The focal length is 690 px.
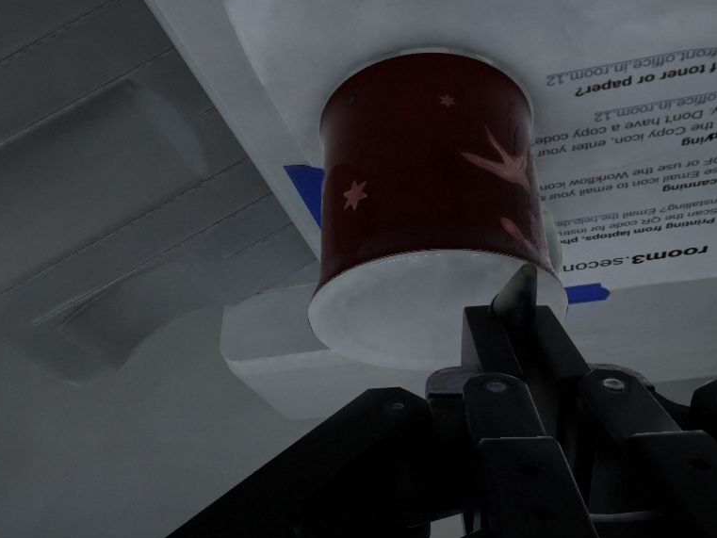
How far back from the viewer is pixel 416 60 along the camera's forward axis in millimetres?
255

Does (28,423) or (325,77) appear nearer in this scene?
(325,77)

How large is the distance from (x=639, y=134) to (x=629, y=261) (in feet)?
0.369

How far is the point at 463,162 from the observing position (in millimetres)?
231

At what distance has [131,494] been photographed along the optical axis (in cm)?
86.8

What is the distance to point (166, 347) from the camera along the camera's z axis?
96.1 centimetres

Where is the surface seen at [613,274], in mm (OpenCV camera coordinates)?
(151, 3, 405)

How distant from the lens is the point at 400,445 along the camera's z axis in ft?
0.365

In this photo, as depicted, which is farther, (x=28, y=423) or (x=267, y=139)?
(x=28, y=423)

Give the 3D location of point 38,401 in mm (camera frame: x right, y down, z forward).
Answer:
(-446, 185, 979)

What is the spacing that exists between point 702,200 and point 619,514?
0.288 metres

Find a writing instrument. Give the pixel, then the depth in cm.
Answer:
(520, 310), 14.9 cm

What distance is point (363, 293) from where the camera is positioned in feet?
0.758

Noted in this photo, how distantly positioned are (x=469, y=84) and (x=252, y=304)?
0.339 meters

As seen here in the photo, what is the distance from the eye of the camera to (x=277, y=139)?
0.304 m

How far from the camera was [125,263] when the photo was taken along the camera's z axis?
461mm

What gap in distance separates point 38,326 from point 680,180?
1.333 feet

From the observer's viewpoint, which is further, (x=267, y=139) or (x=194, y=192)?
(x=194, y=192)
